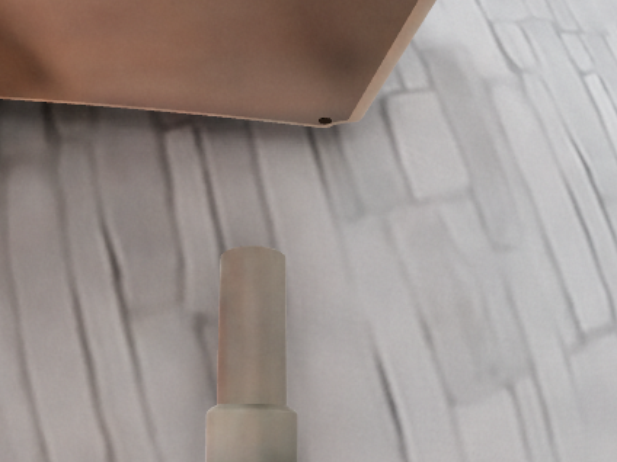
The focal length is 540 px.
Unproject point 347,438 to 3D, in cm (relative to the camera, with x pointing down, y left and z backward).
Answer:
(6.7, -1.2, -16.4)

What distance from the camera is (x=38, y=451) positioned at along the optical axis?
0.144 meters

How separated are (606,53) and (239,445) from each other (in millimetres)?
255

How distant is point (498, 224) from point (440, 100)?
2.17 inches

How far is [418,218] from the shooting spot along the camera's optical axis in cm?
19.1

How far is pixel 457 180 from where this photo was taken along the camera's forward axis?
0.199 m

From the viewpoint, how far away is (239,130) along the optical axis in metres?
0.189

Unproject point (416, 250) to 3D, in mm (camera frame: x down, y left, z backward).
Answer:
(7, -38, -187)

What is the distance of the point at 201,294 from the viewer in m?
0.169

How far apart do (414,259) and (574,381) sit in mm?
81

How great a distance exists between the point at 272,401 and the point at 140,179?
9.9 cm

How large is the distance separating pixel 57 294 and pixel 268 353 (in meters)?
0.086

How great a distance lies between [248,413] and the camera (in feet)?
0.345

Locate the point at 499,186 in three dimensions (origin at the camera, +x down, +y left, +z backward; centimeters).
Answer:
(-1.7, -7.5, -20.2)

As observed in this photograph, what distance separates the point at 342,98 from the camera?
0.513 ft

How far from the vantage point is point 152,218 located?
0.569 feet

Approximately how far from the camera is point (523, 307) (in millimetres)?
189

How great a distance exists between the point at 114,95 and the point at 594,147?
0.658 ft
